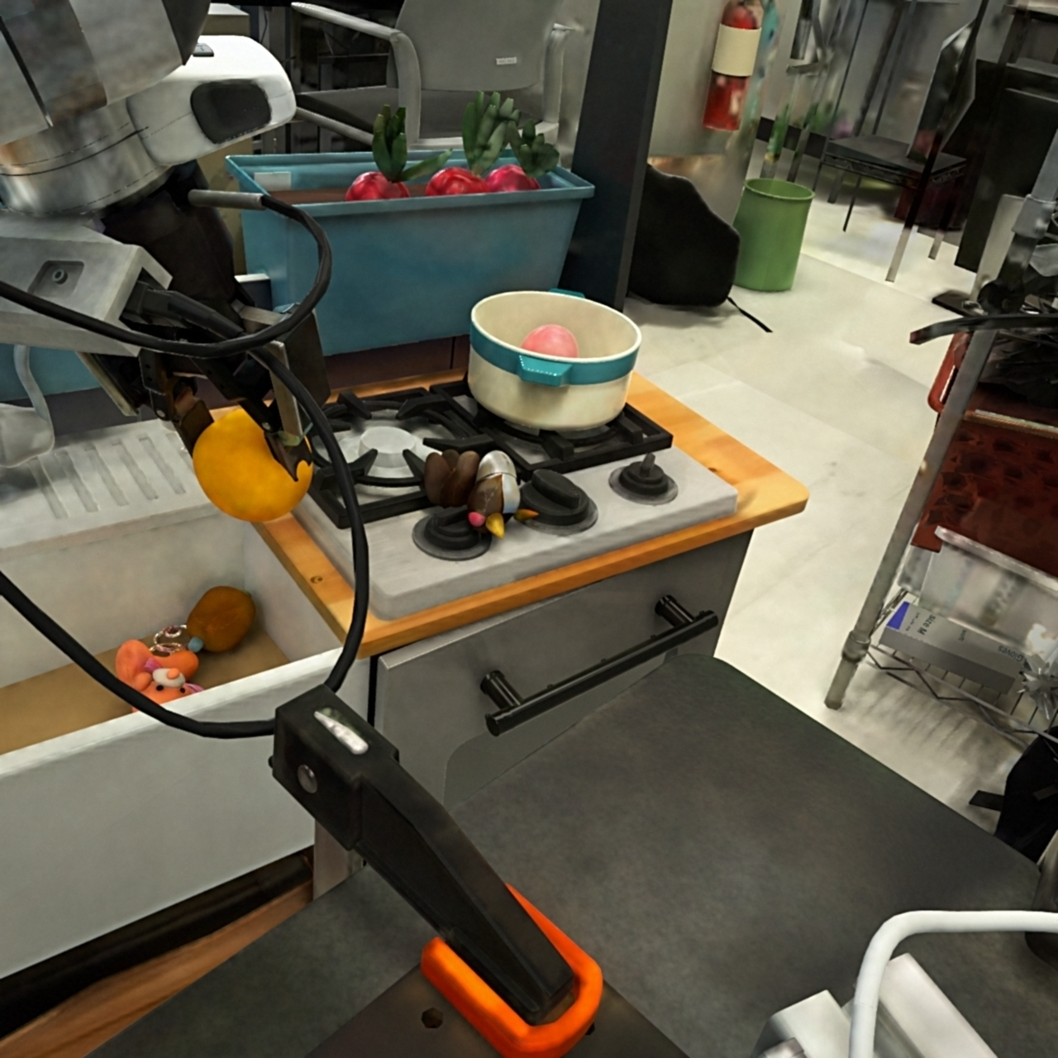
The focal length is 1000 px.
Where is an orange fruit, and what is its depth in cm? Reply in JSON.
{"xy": [245, 461], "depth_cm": 52.6}
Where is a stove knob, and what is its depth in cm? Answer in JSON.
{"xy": [548, 495], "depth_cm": 65.0}
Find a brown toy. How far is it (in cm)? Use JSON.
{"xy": [468, 475], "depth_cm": 61.0}
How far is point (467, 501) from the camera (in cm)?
61.8
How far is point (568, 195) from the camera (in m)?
0.767
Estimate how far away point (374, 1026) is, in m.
0.229
